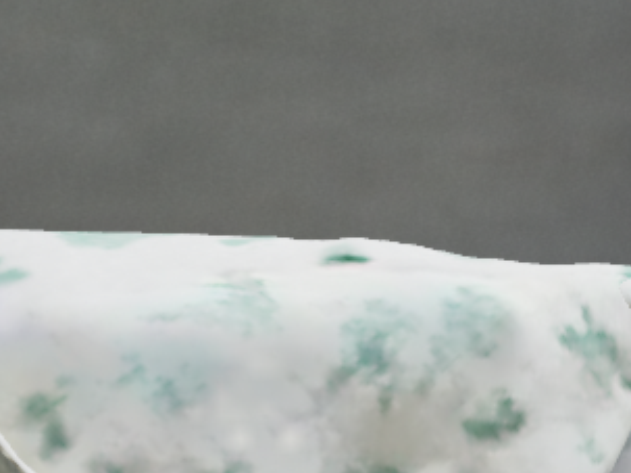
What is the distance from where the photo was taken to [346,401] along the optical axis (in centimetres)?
17.7

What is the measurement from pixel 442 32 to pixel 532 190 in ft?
0.34

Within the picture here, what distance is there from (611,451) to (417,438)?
0.099ft

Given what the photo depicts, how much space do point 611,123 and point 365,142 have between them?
12.7 cm

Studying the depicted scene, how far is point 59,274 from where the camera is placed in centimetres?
17.8

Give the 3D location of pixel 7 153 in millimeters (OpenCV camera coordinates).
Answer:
(-142, -38, 565)

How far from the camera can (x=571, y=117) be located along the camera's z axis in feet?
1.98

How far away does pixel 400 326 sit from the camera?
17.8 cm

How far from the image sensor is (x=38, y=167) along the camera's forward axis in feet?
1.87

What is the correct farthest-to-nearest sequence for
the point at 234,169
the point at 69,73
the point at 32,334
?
the point at 234,169, the point at 69,73, the point at 32,334

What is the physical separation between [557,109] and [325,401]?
0.45 metres

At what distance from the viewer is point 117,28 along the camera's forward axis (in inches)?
21.39

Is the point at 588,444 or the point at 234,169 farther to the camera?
the point at 234,169

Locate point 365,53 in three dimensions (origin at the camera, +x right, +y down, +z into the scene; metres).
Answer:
(0.024, -0.086, 0.568)

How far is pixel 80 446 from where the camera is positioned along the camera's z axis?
0.560 ft

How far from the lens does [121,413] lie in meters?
0.17

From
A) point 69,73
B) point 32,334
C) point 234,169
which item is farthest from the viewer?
point 234,169

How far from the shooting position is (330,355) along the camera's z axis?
17.6 cm

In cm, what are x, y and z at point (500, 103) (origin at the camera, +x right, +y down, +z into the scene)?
(9.1, -6.5, 59.2)

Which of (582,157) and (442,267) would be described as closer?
(442,267)
